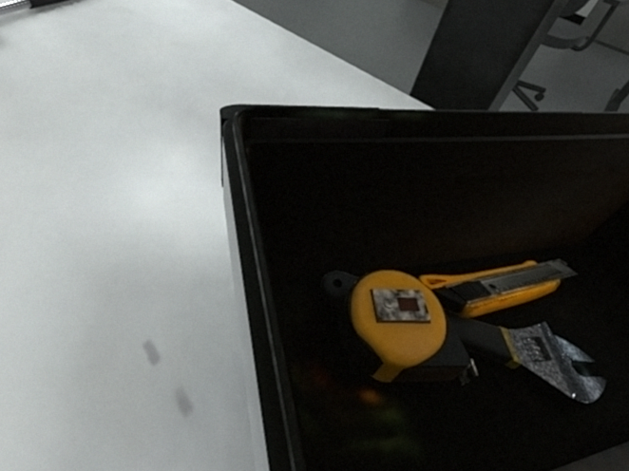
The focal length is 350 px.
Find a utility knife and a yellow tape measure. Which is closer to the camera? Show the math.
Utility knife: pixel (501, 292), depth ≈ 25.9 cm
Yellow tape measure: pixel (376, 319), depth ≈ 20.1 cm
Compare the depths: 20.1 < 25.9
Closer: yellow tape measure
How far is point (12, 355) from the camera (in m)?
0.20
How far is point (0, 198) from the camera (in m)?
0.28
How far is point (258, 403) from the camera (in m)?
0.08
